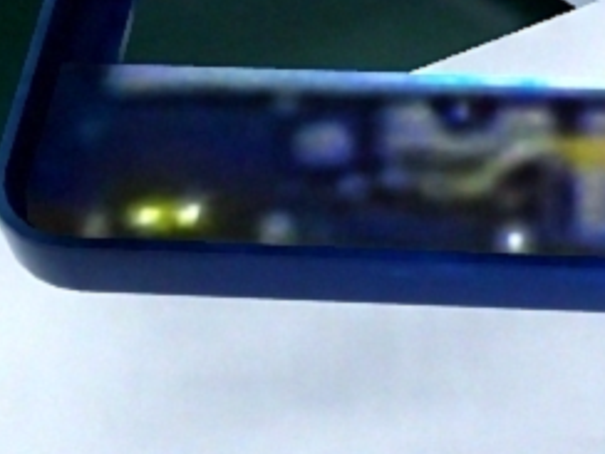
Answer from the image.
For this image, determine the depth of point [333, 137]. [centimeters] That's 15.9 cm.
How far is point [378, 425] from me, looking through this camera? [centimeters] It's roughly 19.9 cm from the lens.
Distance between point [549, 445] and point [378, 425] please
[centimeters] approx 2.0 cm
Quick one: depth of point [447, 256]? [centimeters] That's 14.5 cm.
